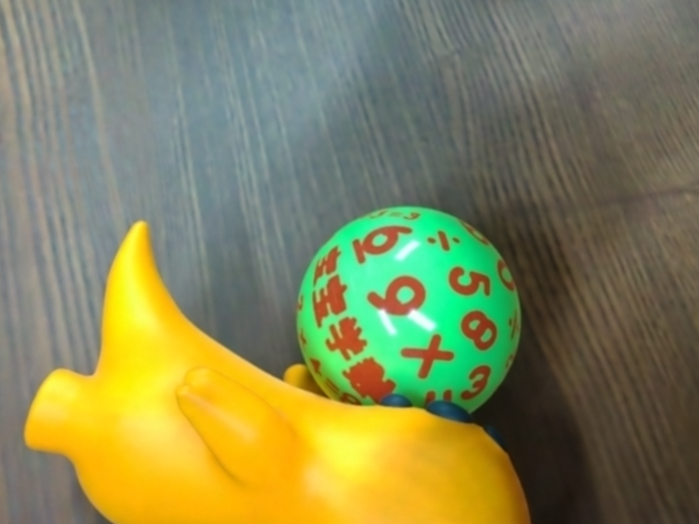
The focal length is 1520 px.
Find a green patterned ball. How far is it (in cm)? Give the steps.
Position in the image: (377, 324)
Edge pixels: (298, 300), (520, 315)
Span in the image = sqrt((520 - 298)^2 + (315 - 300)^2) = 223 px
True span ≈ 6.4 cm
Distance from the camera = focal length * true span / span in the image = 1520 * 6.4 / 223 = 43.6 cm
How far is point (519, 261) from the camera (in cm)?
50.6
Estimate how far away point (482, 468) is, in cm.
39.5
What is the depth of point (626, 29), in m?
0.57
